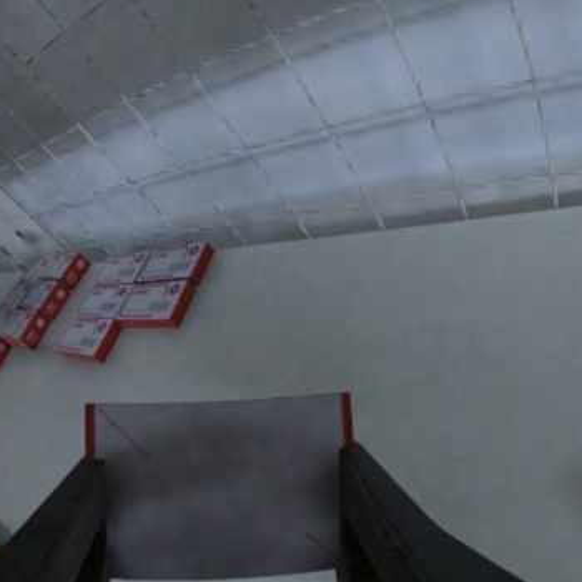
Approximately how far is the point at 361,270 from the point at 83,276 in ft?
1.06

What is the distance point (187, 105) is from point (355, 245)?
167 mm

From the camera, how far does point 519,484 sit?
0.18 metres

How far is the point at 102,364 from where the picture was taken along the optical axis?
14.39 inches

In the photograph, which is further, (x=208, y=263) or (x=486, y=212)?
(x=208, y=263)

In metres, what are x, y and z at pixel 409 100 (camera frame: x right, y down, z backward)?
(0.081, -0.120, -0.285)

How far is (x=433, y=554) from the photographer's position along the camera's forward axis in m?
0.06

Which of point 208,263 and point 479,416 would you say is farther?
point 208,263

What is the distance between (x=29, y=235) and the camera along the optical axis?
1.718ft

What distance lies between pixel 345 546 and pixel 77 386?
336 mm

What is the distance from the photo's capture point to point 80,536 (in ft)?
0.21

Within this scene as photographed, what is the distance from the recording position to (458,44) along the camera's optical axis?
0.24m

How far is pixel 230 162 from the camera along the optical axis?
15.00 inches

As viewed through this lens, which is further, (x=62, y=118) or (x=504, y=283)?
(x=62, y=118)

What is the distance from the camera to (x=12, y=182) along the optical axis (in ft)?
1.67

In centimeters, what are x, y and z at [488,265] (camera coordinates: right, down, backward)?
(11.2, -1.2, -25.3)

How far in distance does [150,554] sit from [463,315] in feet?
0.67
